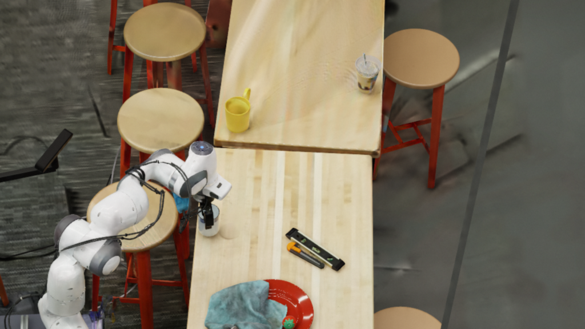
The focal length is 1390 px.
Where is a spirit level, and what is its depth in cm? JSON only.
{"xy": [329, 257], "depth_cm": 457.9}
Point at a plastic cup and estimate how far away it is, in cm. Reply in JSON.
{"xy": [368, 81], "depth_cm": 502.7}
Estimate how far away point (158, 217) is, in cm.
405.2
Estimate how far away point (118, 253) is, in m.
3.963
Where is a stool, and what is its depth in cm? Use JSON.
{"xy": [178, 34], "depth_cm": 569.8}
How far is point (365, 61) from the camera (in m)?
4.991
